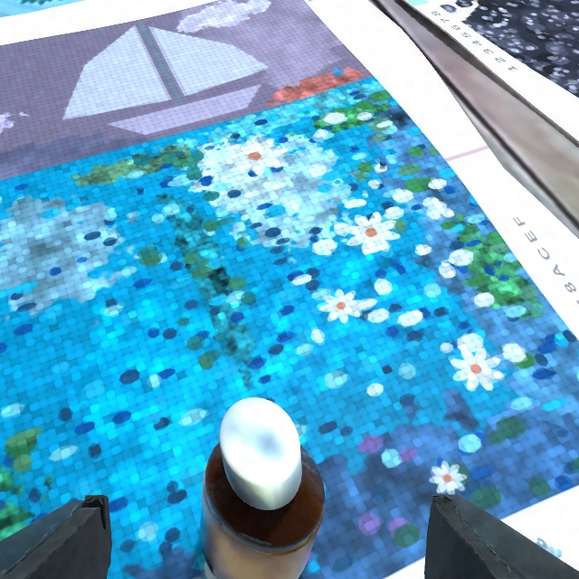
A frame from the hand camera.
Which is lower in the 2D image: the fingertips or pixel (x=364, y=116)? The fingertips
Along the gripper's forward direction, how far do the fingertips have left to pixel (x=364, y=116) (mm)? Approximately 218 mm
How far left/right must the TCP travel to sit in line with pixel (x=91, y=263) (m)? Left: 0.065 m
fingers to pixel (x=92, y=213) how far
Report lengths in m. Approximately 0.180 m
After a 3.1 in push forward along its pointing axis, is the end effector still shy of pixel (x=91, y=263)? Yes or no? Yes
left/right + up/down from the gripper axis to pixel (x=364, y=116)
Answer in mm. Right: 35 mm / up: 33 mm
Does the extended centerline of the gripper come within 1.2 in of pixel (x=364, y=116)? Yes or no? No
